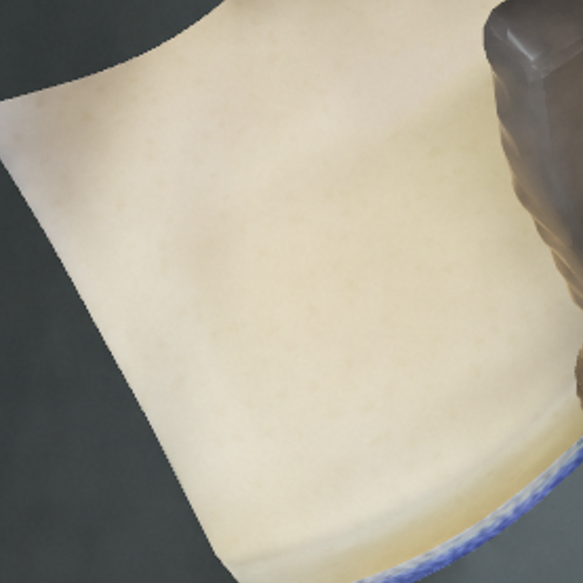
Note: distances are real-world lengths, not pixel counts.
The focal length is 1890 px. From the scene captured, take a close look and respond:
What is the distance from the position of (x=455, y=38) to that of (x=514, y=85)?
65 mm

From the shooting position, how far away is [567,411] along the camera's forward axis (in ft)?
0.689

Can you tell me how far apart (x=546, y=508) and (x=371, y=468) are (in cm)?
14.5

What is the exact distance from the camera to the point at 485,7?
0.739 feet

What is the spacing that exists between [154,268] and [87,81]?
1.14 inches

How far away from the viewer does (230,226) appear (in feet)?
0.714

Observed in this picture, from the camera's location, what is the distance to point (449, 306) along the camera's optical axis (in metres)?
0.209

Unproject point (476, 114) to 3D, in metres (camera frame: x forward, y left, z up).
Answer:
(0.219, -0.021, 0.020)

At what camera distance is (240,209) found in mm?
218

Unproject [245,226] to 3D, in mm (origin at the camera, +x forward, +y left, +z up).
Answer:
(217, 5, 7)

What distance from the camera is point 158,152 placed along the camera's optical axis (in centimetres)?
22.4

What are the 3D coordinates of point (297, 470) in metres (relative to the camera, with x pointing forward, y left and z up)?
(0.205, -0.001, -0.019)

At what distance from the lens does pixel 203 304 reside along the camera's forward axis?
21.4 centimetres

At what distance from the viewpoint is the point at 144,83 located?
0.230m

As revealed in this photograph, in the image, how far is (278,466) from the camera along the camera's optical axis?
205mm
